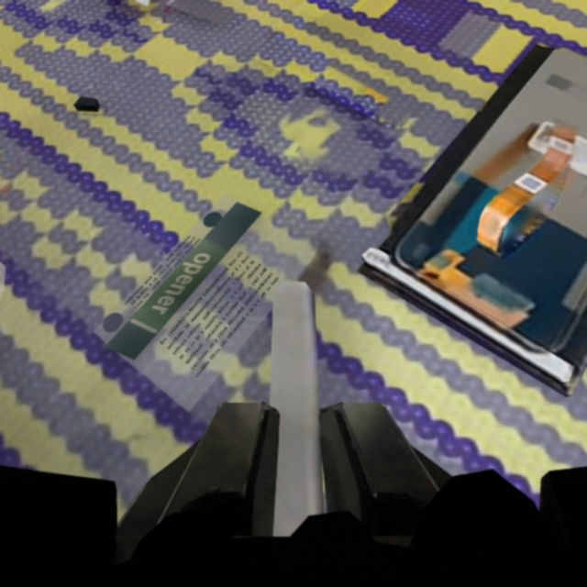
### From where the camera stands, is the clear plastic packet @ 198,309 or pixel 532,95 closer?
the clear plastic packet @ 198,309

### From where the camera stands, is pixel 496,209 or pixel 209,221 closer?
pixel 496,209

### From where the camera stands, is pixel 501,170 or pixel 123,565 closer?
pixel 123,565

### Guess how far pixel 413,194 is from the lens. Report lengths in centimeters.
17.8 cm

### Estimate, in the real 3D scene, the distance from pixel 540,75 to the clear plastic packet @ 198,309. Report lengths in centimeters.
21.2 cm

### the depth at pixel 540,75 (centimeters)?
19.9 cm

